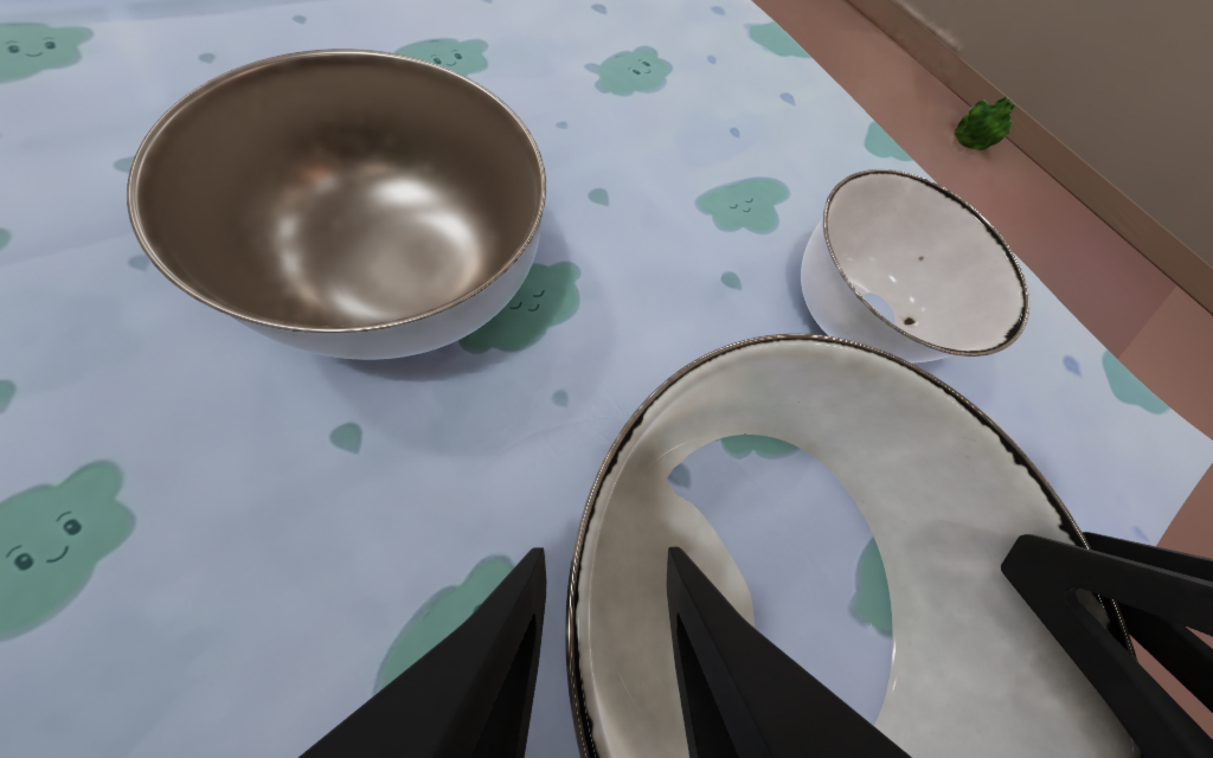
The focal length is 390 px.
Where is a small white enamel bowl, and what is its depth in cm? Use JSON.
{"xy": [890, 224], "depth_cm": 22.5}
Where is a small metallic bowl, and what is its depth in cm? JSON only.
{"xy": [367, 252], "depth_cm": 18.3}
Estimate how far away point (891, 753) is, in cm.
4.1
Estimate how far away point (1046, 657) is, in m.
0.122
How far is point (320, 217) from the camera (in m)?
0.178
